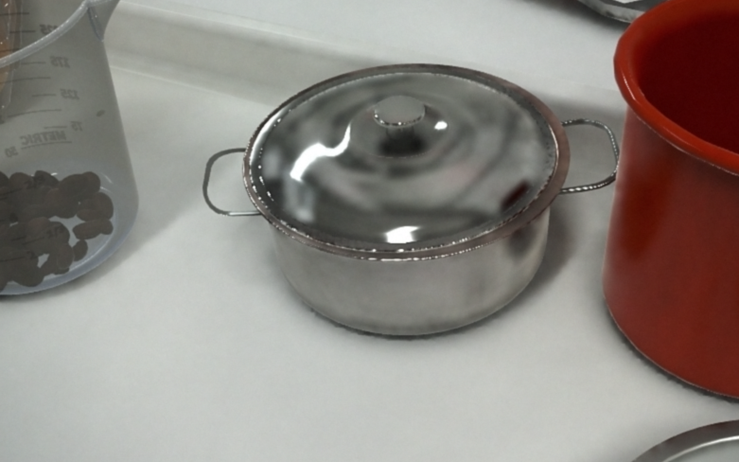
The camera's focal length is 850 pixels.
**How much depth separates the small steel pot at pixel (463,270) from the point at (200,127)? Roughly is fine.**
Roughly 11 centimeters.

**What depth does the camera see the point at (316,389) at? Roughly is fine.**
Depth: 24 centimeters.

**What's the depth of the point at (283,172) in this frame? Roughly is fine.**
Roughly 25 centimeters from the viewpoint.

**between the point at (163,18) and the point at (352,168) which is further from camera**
The point at (163,18), by depth.

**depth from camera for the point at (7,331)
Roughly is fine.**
That's 27 centimeters.

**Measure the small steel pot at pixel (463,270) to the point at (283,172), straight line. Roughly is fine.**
I get 6 centimeters.

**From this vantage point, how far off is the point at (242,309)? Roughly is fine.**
About 27 centimeters from the camera.

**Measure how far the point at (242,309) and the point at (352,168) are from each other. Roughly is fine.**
The distance is about 6 centimeters.

